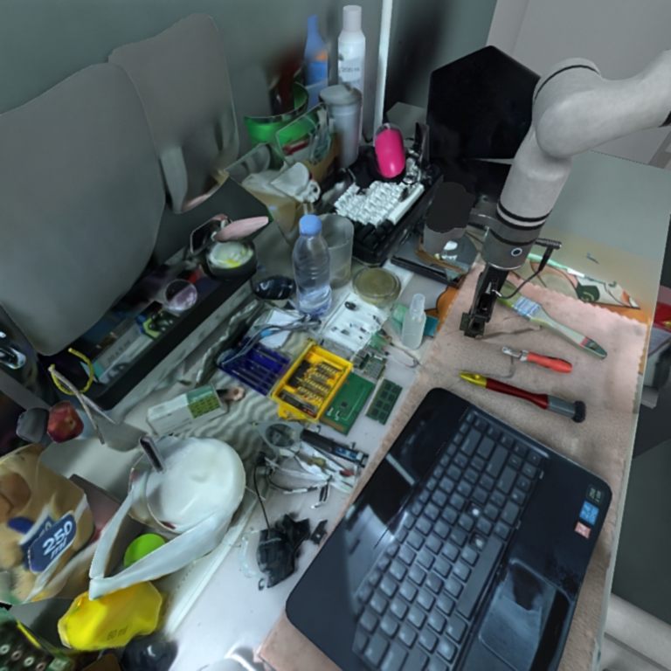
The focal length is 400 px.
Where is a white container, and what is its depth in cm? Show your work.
Location: (196, 508)
Opposite edges: (121, 506), (219, 544)
Apparent size = √((219 − 121)² + (544 − 506)²) = 105 px
Real size ≈ 10.6 cm
Depth = focal length × real size / apparent size = 400 × 10.6 / 105 = 40.4 cm
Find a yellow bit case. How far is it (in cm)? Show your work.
Location: (307, 402)
Opposite edges: (287, 419), (331, 352)
Apparent size = √((331 − 287)² + (419 − 352)²) = 80 px
Real size ≈ 12.3 cm
Depth = focal length × real size / apparent size = 400 × 12.3 / 80 = 61.5 cm
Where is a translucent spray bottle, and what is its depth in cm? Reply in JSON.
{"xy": [413, 324], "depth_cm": 59.1}
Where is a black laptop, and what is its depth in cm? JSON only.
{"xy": [443, 518], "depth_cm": 46.9}
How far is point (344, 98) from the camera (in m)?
0.691
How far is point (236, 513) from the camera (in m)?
0.502
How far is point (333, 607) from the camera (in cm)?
42.2
